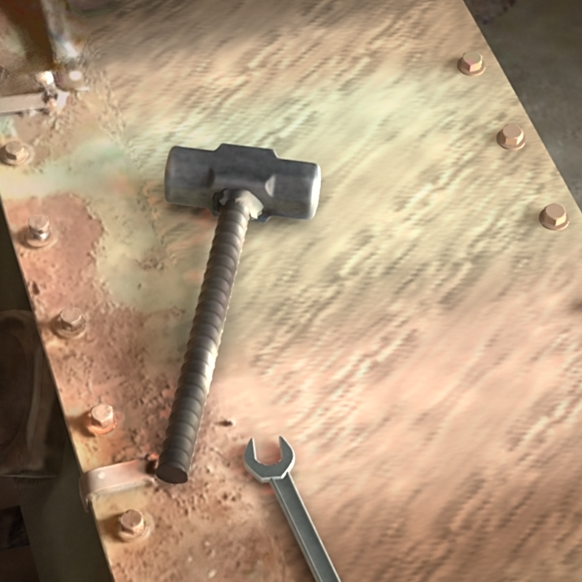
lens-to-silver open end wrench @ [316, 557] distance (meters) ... 1.34
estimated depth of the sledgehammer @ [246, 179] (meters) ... 1.51
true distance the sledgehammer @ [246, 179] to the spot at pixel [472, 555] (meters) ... 0.35
